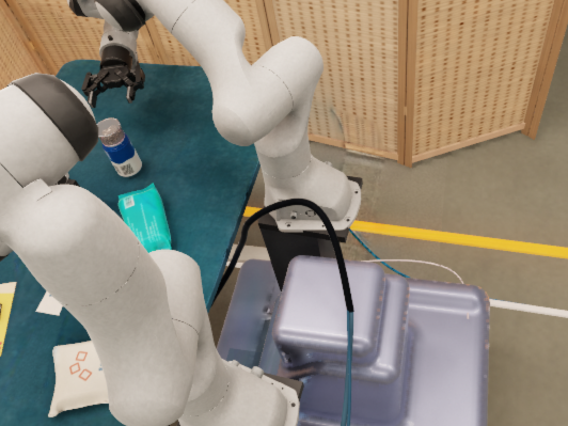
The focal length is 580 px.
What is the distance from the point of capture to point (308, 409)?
139.7 cm

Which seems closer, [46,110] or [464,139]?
[46,110]

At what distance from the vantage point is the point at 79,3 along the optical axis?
1435 millimetres

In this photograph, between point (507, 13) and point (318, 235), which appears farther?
point (507, 13)

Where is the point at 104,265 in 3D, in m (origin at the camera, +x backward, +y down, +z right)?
(-0.615, 0.054, -0.186)

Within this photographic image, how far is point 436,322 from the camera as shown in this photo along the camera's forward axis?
4.960 feet

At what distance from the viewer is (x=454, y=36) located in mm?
1853

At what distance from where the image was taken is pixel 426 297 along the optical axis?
1.545 metres

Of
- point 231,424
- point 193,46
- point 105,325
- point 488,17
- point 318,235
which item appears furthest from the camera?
point 488,17

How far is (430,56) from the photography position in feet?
6.204

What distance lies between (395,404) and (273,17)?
1350 mm

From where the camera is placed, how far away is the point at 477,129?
2.244 metres

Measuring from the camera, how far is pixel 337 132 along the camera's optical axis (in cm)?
235.9

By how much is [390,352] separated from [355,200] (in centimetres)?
35.0

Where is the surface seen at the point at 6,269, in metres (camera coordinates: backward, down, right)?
(-1.383, 0.131, -0.637)

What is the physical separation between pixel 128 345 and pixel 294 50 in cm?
61.6

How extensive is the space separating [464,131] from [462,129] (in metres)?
0.019
